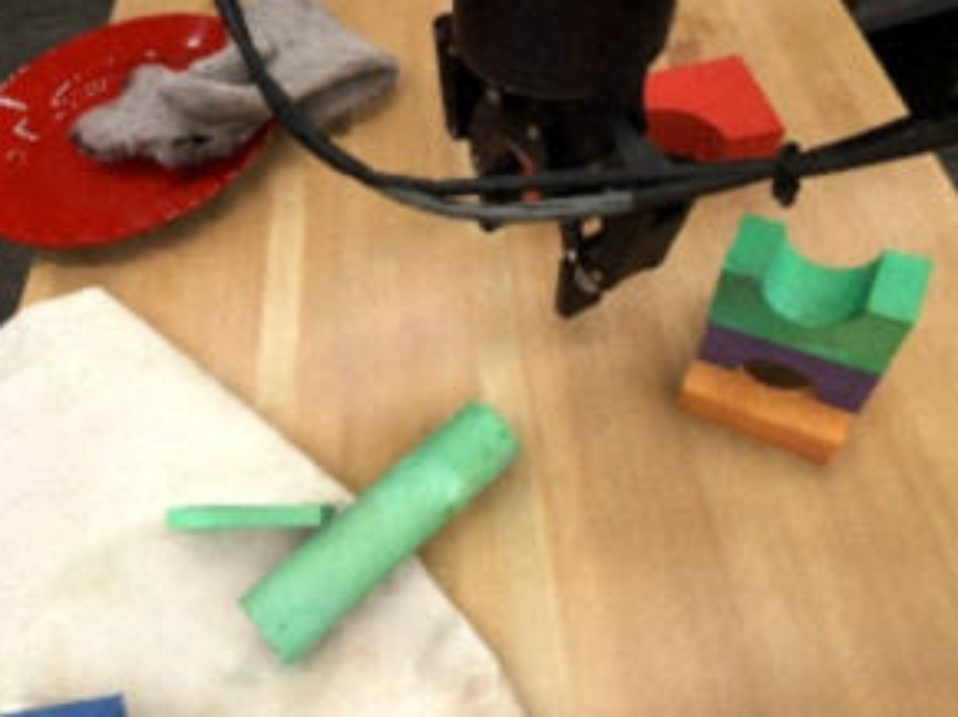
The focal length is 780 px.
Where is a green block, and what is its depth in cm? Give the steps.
Pixel: (325, 586)
Opposite edges: (262, 634), (501, 418)
Apparent span = sqrt((501 - 262)**2 + (634 - 418)**2) = 322 px
Real span ~ 14.8 cm
Distance = focal length * real span / apparent span = 780 * 14.8 / 322 = 35.9 cm
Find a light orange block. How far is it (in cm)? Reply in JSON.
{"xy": [758, 401], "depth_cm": 37.9}
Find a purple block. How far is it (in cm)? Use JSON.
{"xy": [840, 381], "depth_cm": 35.3}
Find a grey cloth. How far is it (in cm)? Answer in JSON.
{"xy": [206, 94], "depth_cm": 51.1}
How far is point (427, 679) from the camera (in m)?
0.343
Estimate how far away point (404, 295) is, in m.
0.479
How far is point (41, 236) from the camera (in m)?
0.529
